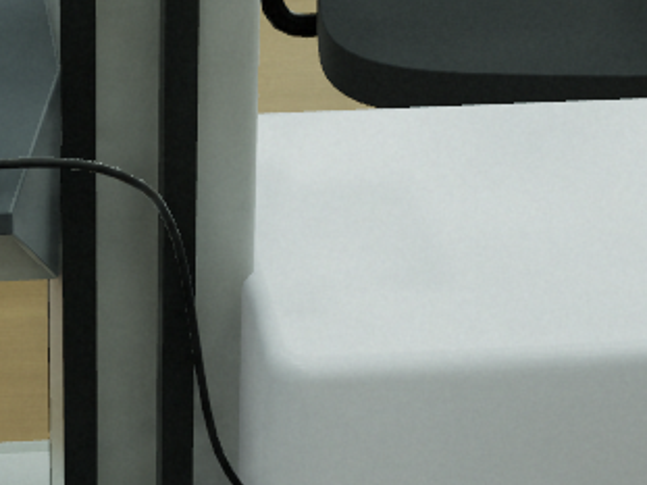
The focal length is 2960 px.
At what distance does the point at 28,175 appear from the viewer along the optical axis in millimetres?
1969

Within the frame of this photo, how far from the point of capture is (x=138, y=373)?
2.243 m

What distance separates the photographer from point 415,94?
319.2 centimetres

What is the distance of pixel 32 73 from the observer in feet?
6.902

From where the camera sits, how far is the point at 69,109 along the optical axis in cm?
213.0

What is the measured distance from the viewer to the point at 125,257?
86.46 inches

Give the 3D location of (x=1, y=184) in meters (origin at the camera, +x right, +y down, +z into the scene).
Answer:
(-0.212, -0.038, 1.941)

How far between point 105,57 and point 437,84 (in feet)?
3.602

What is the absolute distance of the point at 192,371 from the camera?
220.8cm

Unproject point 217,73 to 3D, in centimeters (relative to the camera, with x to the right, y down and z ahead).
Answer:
(-7.7, -12.2, 214.1)

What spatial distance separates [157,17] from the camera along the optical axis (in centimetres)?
211.3

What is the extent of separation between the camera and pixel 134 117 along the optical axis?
7.040ft

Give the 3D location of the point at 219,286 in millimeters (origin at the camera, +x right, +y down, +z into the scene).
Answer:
(-78, 33, 2220)
